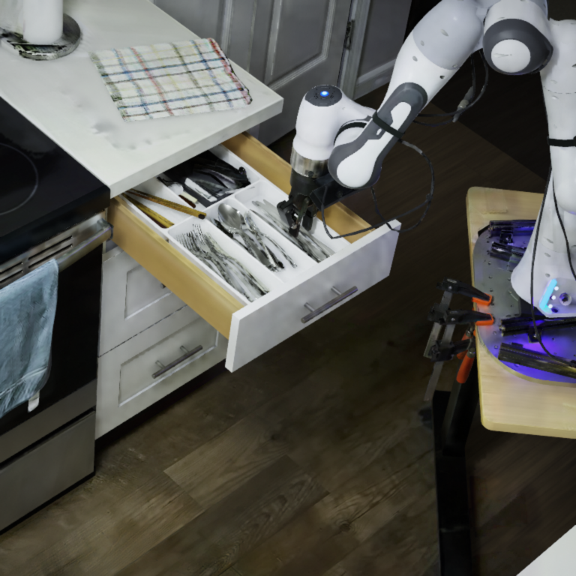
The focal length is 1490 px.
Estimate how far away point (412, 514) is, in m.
3.587
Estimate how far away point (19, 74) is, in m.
3.141
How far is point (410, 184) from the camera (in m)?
4.474
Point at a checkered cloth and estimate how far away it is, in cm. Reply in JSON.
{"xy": [154, 80], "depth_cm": 317.6}
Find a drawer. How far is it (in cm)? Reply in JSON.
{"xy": [292, 309], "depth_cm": 292.3}
